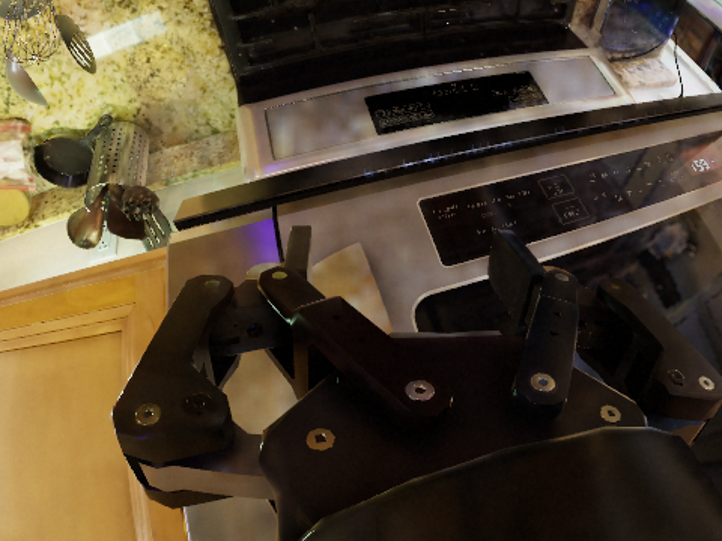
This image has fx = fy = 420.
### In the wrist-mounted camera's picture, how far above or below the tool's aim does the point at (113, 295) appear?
A correction of 110 mm down.

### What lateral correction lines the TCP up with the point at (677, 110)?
Close to 293 mm to the right.

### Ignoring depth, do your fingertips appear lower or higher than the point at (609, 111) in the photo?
The fingertips are lower in the photo.

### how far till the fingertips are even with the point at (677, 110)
Around 152 mm to go.

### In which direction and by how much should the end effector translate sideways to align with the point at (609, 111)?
Maybe 218 mm to the right.

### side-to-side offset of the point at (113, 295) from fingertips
For the point at (113, 295): 218 mm to the left.

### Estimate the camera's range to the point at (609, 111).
About 302 mm from the camera.

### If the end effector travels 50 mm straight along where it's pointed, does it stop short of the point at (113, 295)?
Yes.

